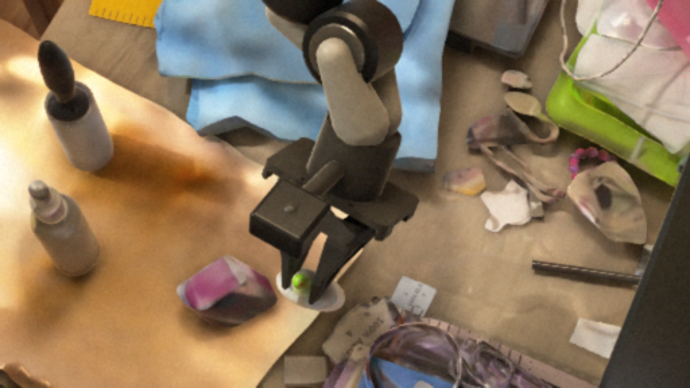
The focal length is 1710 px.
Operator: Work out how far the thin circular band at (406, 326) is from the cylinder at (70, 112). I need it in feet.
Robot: 1 ft.
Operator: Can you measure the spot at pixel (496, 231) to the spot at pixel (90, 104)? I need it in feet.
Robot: 1 ft.
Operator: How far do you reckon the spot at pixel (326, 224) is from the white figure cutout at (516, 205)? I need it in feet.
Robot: 1 ft.
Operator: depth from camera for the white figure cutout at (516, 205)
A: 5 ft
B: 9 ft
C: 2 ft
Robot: A
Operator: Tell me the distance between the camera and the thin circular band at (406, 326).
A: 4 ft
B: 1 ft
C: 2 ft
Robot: A
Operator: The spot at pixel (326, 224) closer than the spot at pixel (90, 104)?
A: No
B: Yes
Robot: B
